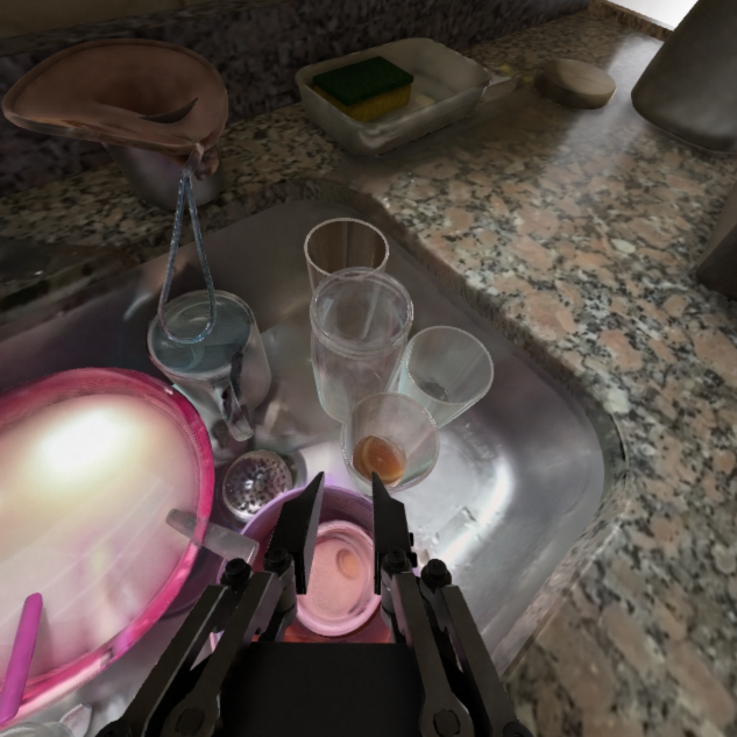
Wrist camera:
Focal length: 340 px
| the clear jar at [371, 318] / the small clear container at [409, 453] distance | 11.6 cm. |
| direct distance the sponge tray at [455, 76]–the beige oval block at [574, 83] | 13.5 cm. |
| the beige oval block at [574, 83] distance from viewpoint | 36.7 cm. |
